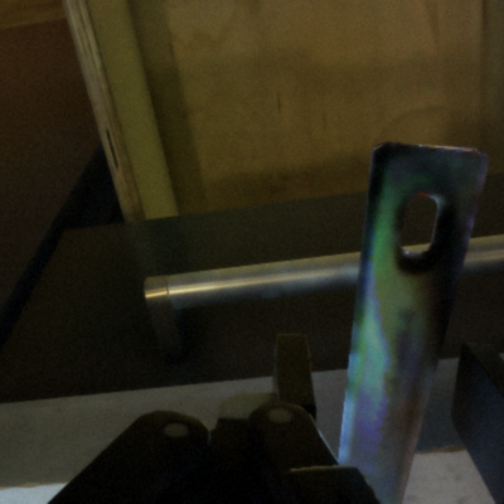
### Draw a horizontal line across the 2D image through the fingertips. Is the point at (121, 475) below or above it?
below

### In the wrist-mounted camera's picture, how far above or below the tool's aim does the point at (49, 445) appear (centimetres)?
3.5 down

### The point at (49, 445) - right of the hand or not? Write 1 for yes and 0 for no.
0

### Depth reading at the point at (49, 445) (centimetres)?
20.3

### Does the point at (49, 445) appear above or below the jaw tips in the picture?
below

